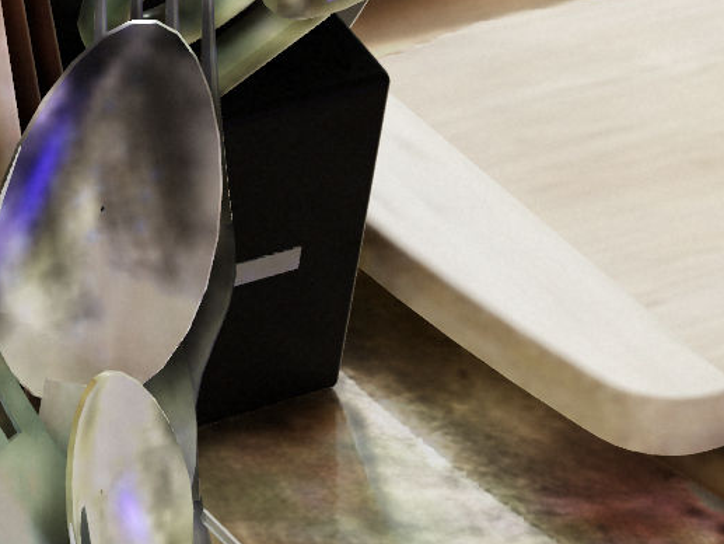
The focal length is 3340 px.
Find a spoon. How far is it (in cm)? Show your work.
Position in the image: (81, 309)
Edges: (53, 441), (155, 19)
Size in pixels = sqrt((155 - 53)^2 + (441 - 19)^2) = 434 px
Physical size: about 6.8 cm
Distance = focal length * physical size / size in pixels = 3340 * 6.8 / 434 = 52.3 cm
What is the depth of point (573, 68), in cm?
95.8
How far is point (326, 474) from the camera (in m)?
0.848
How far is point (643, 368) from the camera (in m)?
0.832
